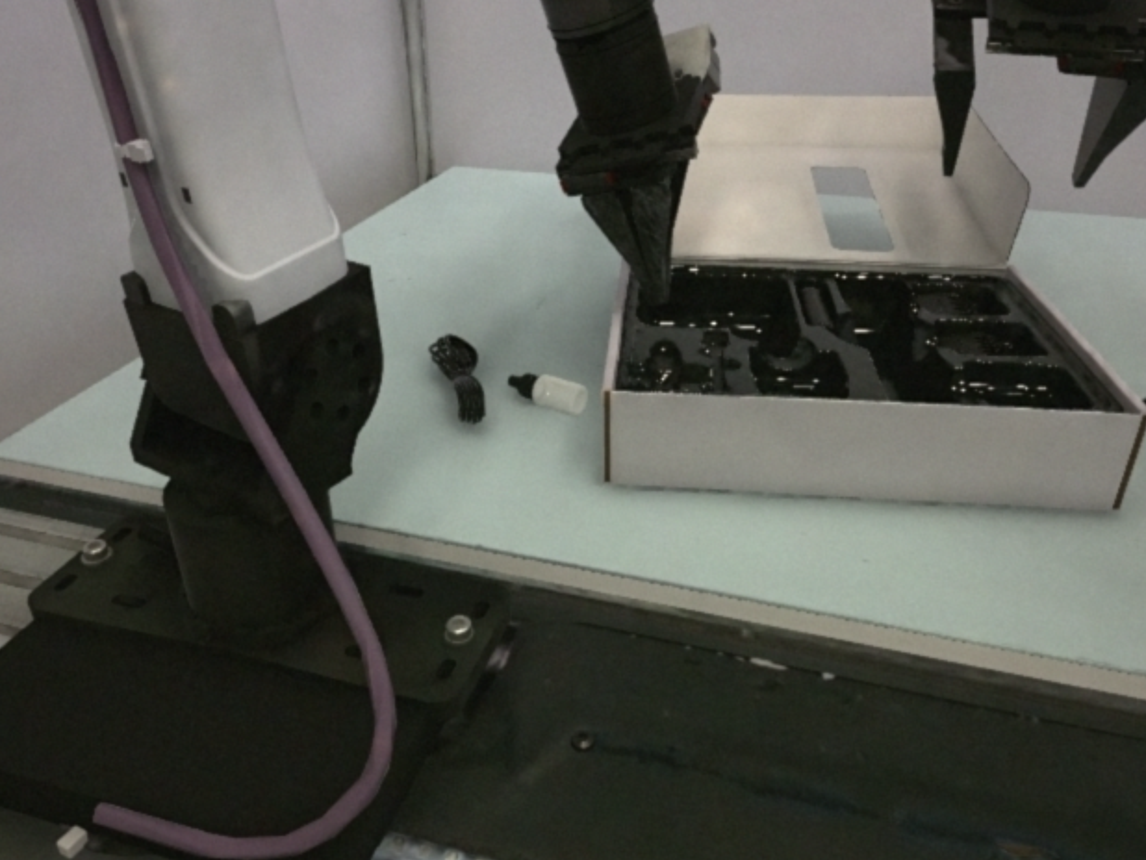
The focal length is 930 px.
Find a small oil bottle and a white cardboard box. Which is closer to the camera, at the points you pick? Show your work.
Small oil bottle: at (568, 403), depth: about 57.3 cm
White cardboard box: at (798, 182), depth: about 76.5 cm
Depths: 57.3 < 76.5
Answer: small oil bottle
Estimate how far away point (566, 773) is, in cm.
34.1
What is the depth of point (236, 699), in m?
0.35
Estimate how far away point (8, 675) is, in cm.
36.1
